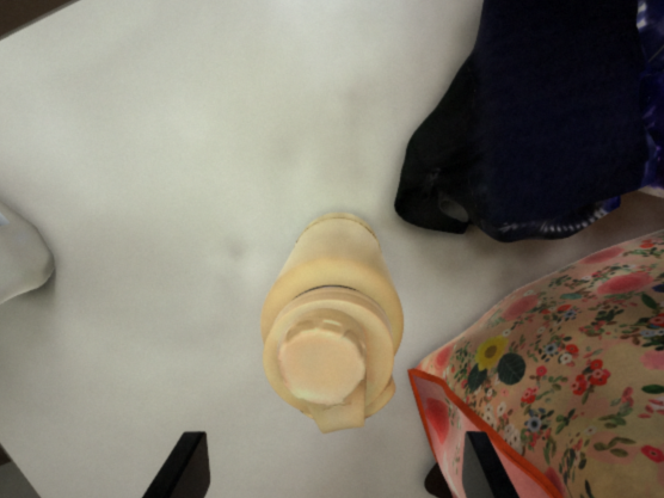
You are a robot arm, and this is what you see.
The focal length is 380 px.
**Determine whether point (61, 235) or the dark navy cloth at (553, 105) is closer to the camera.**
the dark navy cloth at (553, 105)

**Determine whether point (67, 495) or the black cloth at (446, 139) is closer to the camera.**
the black cloth at (446, 139)

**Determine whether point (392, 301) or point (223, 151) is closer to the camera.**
point (392, 301)

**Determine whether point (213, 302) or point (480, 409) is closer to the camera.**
point (480, 409)

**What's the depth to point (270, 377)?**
approx. 20.5 cm

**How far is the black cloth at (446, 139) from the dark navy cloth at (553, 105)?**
approx. 9.6 cm

